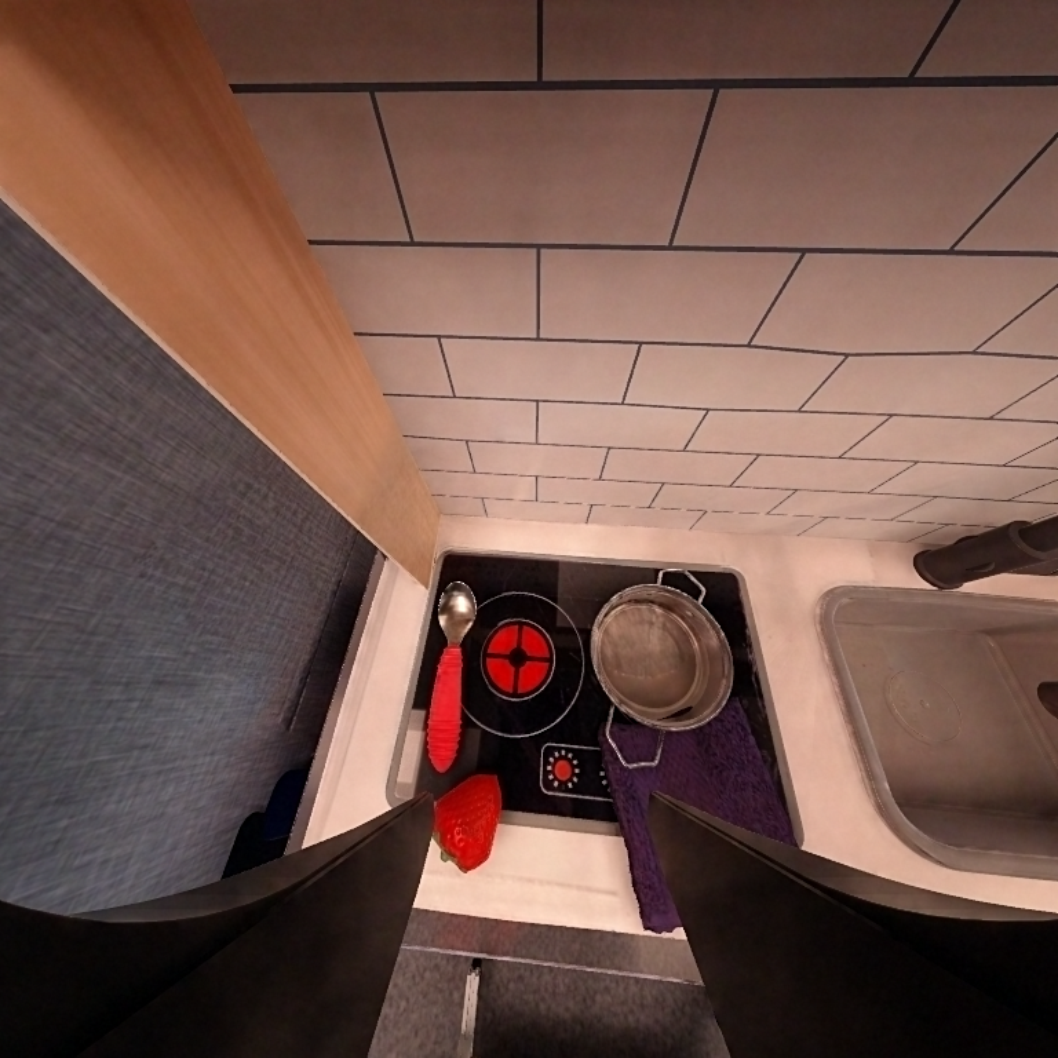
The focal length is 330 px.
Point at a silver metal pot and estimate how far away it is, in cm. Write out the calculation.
Position in the image: (690, 660)
Edges: (604, 691), (725, 639)
Size in pixels = √((725 − 604)² + (691 − 639)²) = 132 px
Actual size ≈ 9.7 cm
Depth = focal length × actual size / size in pixels = 330 × 9.7 / 132 = 24.2 cm
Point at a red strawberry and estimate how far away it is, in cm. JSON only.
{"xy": [469, 843], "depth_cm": 18.4}
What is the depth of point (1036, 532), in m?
0.229
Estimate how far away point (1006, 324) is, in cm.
13.8
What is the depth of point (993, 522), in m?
0.268
